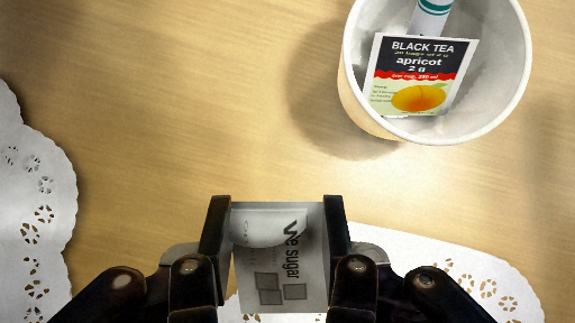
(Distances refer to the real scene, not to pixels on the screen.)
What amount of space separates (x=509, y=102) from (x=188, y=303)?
190 millimetres

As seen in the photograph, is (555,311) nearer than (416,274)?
No

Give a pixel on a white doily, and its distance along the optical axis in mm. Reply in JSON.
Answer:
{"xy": [12, 193], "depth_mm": 316}

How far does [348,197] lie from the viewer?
0.329 meters

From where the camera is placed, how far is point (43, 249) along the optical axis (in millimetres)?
315

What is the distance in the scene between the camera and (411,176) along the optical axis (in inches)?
13.03

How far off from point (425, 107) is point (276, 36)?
108 millimetres

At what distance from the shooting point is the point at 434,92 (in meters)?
0.294

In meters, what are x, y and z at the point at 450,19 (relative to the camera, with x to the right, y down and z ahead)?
(0.097, -0.084, 0.291)

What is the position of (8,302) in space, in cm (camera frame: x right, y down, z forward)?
(-17.9, 9.0, 31.6)

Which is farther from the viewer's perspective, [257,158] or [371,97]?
[257,158]

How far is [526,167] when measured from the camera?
0.335 meters

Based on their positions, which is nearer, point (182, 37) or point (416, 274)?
point (416, 274)

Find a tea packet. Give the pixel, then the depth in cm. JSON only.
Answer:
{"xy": [435, 82], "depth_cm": 28.7}

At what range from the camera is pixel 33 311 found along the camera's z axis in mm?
315

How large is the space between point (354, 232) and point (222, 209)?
0.168 meters

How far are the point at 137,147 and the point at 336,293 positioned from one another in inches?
8.84

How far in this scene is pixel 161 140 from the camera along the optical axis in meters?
0.324

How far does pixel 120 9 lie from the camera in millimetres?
324
